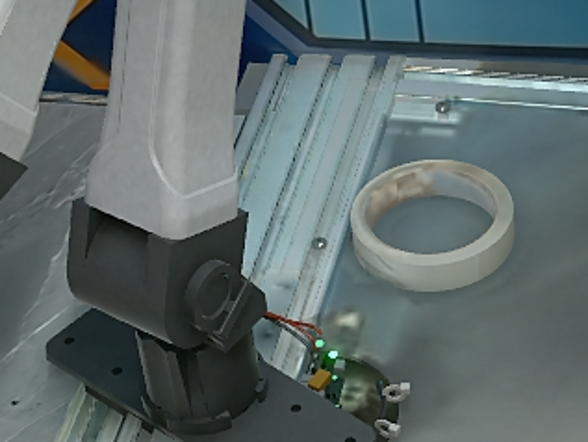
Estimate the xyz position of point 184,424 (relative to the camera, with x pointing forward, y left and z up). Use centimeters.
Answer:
(125.8, 5.9, -10.9)

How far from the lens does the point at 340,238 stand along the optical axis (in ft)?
4.54

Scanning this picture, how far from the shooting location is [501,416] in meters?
1.27

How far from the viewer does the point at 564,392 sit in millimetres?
1279

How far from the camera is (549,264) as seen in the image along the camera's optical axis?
53.49 inches

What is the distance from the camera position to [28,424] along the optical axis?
129.4cm

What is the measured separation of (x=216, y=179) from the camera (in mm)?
1176

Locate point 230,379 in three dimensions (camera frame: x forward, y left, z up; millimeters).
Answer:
(1251, 34, -84)

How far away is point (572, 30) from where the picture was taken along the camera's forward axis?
147.4cm

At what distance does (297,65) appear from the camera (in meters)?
1.52

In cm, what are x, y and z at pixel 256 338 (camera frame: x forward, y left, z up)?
(132.8, 2.1, -6.7)

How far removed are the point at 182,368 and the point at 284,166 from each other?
0.791 ft

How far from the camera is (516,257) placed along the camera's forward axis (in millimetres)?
1367
